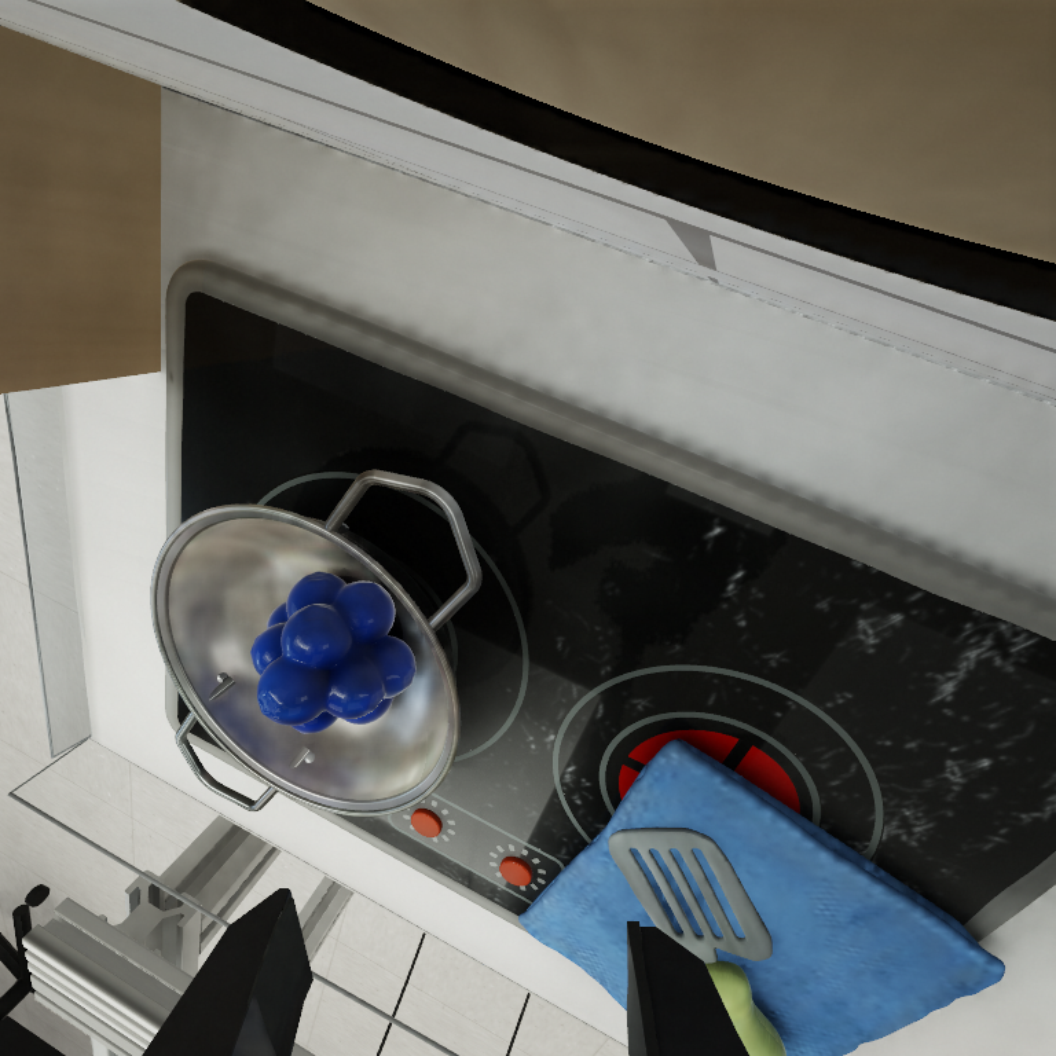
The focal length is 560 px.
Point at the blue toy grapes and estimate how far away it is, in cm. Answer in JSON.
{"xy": [343, 663], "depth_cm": 15.2}
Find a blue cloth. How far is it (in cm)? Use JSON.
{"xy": [873, 953], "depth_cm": 15.6}
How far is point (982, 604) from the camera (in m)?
0.120
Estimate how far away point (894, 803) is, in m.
0.144
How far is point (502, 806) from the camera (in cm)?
19.1
